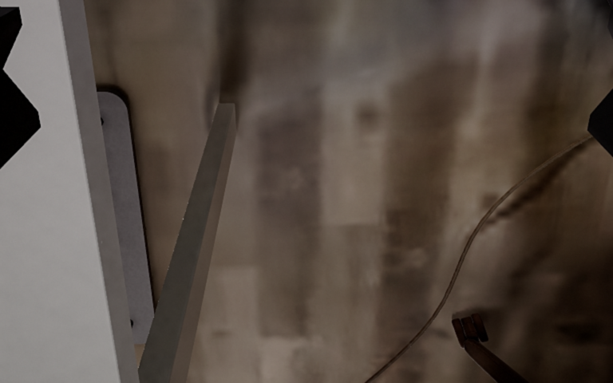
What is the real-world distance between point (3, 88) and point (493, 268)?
1.094 metres

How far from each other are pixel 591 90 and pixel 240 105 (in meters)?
0.510

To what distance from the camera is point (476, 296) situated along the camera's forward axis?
3.799 feet

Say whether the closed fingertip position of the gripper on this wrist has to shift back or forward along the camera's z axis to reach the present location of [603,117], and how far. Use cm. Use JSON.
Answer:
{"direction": "back", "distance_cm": 1.8}

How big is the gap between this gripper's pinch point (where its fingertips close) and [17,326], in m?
0.187

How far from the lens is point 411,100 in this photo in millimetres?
1007

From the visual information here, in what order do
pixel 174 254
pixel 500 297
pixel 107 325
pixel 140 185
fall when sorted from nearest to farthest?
1. pixel 107 325
2. pixel 174 254
3. pixel 140 185
4. pixel 500 297

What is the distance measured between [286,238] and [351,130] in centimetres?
20.8

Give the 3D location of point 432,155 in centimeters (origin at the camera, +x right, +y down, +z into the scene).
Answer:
(19.0, -5.5, 104.5)

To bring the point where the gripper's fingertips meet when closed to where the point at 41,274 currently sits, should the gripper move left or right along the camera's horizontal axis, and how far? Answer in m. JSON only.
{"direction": "left", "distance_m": 0.097}

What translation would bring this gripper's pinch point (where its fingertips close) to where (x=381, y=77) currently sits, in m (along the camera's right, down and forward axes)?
(0.106, -0.135, 0.863)

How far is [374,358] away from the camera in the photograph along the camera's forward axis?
121.3cm

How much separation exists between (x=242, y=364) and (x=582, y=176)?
646mm

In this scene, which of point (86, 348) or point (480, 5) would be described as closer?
point (86, 348)

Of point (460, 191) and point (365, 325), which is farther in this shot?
point (365, 325)

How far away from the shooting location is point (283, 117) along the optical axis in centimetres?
101.6

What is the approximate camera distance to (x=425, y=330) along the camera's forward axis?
3.881 feet

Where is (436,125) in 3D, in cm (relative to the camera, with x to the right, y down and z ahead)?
(19.2, -9.8, 102.4)

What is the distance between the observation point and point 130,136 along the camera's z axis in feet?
3.300

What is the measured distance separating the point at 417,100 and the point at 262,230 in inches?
12.40

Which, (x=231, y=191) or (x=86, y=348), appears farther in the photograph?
(x=231, y=191)

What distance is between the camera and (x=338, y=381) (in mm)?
1235

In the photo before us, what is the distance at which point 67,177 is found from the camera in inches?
9.13

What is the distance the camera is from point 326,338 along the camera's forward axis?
3.914ft

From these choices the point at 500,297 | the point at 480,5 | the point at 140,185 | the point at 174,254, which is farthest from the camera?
the point at 500,297

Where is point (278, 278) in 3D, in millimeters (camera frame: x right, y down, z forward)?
(-47, 144, 1139)

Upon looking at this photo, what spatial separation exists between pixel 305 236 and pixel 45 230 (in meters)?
0.870
